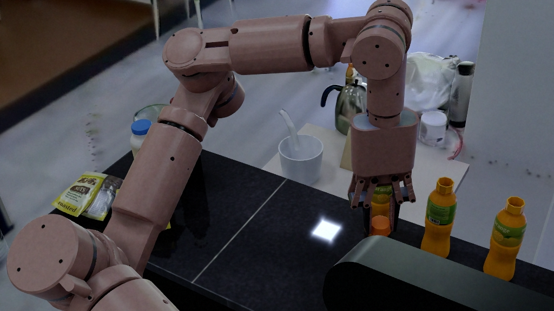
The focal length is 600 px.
Question: How far is the yellow snack packet located at (77, 203) from me, looking through this camera? Use centimetres. Reply in plain English.
Answer: By my estimate, the yellow snack packet located at (77, 203) is 116.1 centimeters from the camera.

Question: Say which is more distant from the camera: the white jar located at (434, 128) or the orange juice bottle located at (508, 225). Reply in plain English.
Answer: Between the white jar located at (434, 128) and the orange juice bottle located at (508, 225), the one lying at greater depth is the white jar.

Question: How far away from the viewer does the point at (381, 34) sit? Use centimetres. Reply in plain English.
Answer: From where the picture was taken, the point at (381, 34) is about 63.0 centimeters away.

Question: What's the range from the camera to the point at (178, 130)? Use centimetres. Reply in plain English.
Answer: The point at (178, 130) is at a depth of 75.6 centimeters.

Question: What's the as-the-crow-flies distance from the orange juice bottle located at (508, 225) to the yellow snack packet located at (77, 203)? Use centimetres. Reply in plain English.
Answer: Measured in 3D, the distance from the orange juice bottle located at (508, 225) to the yellow snack packet located at (77, 203) is 77.7 centimeters.

Question: What depth would a depth sensor at the camera report for the point at (228, 56)? Use centimetres. Reply in plain English.
Answer: Looking through the camera, the point at (228, 56) is about 73.4 centimeters away.

